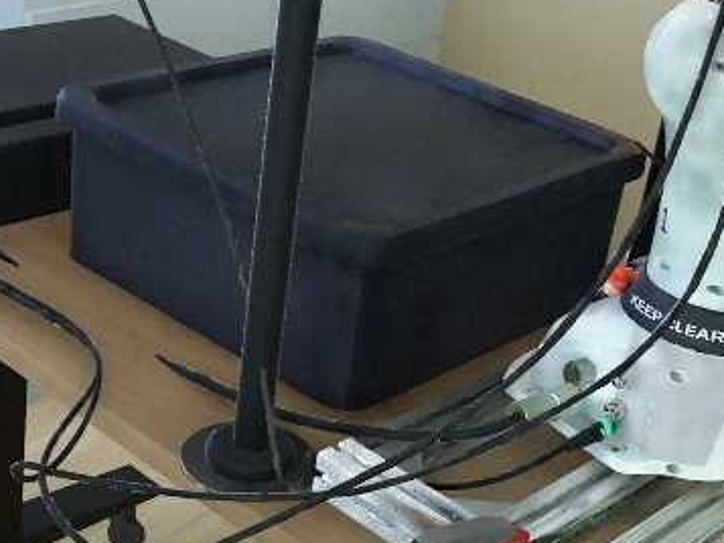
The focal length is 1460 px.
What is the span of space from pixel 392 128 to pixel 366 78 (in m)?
0.158

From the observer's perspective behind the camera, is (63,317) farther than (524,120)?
No

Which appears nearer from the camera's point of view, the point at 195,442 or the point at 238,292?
the point at 195,442

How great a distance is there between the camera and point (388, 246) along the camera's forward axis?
1.184 meters

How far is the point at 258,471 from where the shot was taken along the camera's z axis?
3.763ft

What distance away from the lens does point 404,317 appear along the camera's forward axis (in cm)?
125.9

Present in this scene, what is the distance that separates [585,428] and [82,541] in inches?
16.27

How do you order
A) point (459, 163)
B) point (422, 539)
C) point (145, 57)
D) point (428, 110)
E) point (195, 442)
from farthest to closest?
1. point (145, 57)
2. point (428, 110)
3. point (459, 163)
4. point (195, 442)
5. point (422, 539)

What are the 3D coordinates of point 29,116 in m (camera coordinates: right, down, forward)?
(-0.347, -0.162, 1.538)

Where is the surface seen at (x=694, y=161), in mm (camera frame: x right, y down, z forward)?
(241, -80, 1050)

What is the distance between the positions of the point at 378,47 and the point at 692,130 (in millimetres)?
710

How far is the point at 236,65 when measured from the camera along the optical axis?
5.110ft

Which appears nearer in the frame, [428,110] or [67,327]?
[67,327]

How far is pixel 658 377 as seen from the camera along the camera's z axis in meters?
1.122

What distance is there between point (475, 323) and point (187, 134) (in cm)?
32.3

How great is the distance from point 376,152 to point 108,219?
26.4 cm

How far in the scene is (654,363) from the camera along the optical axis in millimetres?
1128

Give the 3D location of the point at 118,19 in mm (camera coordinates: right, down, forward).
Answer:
(-308, -319, 1856)

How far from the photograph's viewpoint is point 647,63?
101.1 centimetres

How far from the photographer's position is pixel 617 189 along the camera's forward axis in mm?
1456

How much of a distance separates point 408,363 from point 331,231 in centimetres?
16.6

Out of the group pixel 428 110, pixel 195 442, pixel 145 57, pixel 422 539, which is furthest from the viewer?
pixel 145 57

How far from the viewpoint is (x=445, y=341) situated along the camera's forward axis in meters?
1.324
